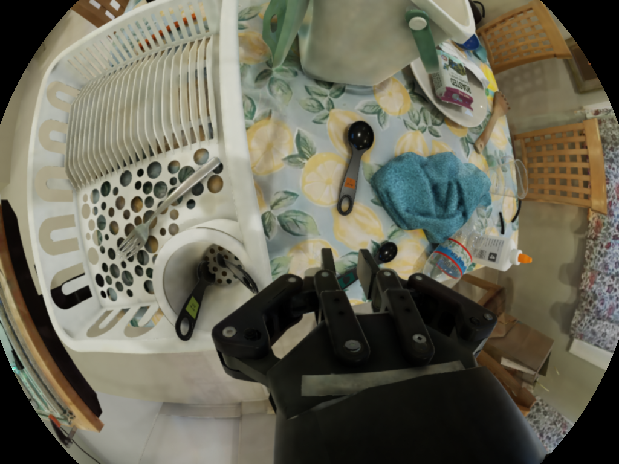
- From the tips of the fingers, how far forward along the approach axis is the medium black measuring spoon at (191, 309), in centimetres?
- 1.7cm
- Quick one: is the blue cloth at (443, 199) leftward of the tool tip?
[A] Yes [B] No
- B
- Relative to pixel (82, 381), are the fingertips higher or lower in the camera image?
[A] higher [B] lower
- A
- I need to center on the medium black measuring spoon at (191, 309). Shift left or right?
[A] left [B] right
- A
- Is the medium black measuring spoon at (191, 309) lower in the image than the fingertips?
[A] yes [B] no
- A
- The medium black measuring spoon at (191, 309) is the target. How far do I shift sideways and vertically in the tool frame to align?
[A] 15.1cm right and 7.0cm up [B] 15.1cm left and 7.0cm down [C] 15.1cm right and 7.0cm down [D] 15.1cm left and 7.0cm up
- B
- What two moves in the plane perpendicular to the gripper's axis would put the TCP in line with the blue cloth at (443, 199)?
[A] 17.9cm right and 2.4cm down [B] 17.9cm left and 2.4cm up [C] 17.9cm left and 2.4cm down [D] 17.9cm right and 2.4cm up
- D
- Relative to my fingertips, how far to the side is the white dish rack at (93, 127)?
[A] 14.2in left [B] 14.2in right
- A
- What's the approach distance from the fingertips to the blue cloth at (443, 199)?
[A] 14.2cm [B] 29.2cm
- A
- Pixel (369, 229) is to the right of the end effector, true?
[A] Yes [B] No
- A
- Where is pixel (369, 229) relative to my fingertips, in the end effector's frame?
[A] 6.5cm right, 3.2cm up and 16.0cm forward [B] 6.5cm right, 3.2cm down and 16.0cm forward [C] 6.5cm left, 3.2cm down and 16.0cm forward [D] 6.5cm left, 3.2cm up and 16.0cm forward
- B
